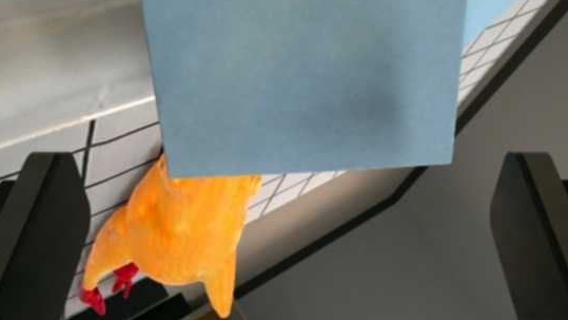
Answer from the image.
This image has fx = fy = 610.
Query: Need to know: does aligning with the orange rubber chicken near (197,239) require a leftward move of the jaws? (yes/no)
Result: yes
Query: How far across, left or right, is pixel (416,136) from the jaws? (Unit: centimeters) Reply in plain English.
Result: The side offset from the fingertips to pixel (416,136) works out to 3.0 cm right.
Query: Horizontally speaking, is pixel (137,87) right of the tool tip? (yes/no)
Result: no
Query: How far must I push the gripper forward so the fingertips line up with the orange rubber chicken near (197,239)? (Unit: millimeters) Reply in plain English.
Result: The remaining forward travel before the fingers are even with the orange rubber chicken near (197,239) is 126 mm.
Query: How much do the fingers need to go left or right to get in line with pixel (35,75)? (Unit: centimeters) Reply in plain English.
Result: Measured sideways from the fingers, the position of pixel (35,75) is 7.3 cm left.
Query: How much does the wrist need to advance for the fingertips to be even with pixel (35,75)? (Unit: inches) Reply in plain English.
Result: The fingertips would come level with pixel (35,75) after a forward move of 1.9 in.
